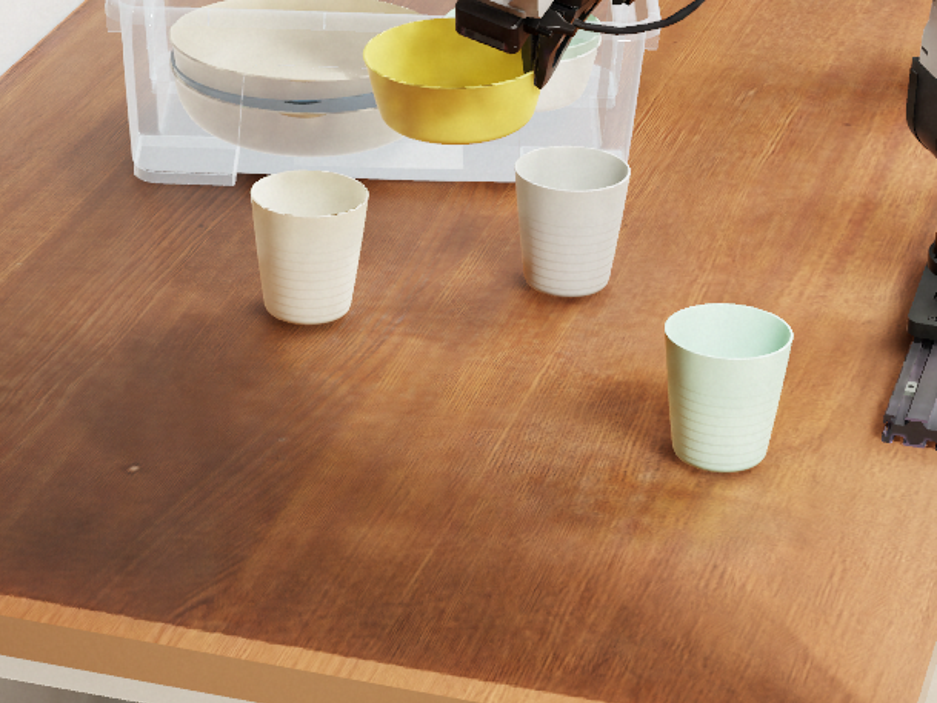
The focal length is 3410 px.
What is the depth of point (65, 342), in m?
2.193
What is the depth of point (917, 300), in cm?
219.5
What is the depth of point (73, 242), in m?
2.333
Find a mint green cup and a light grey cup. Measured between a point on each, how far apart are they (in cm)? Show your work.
Mint green cup: at (743, 357), depth ≈ 207.7 cm
Light grey cup: at (585, 186), depth ≈ 229.3 cm
Gap in the image plane ≈ 14.1 cm
Depth gap = 229.3 − 207.7 = 21.6 cm
Straight-line distance = √(gap in the image plane² + depth gap²) = √(14.1² + 21.6²) = 25.8 cm
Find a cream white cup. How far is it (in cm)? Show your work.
Location: (325, 253)
Edge pixels: (310, 171), (310, 324)
Apparent size = 324 − 171 = 153 px
Real size ≈ 10.4 cm
Distance from the camera = focal length × real size ÷ apparent size = 3410 × 10.4 ÷ 153 = 231.8 cm
